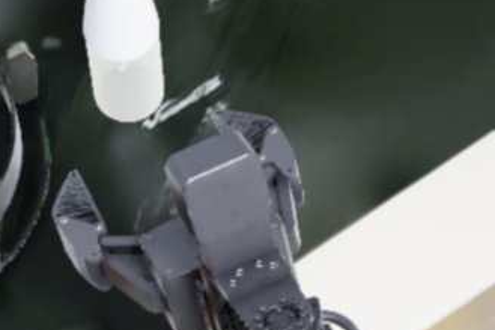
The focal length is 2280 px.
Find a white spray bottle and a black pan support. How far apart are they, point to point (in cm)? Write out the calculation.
White spray bottle: at (125, 98), depth ≈ 155.5 cm
Black pan support: at (12, 74), depth ≈ 155.6 cm
Offset across the image ≈ 7.9 cm
Depth offset = 155.6 - 155.5 = 0.1 cm
Straight-line distance = √(offset across the image² + depth offset²) = √(7.9² + 0.1²) = 7.9 cm
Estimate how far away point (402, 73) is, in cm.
159.5
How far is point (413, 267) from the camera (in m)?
1.54
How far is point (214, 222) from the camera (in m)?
1.23
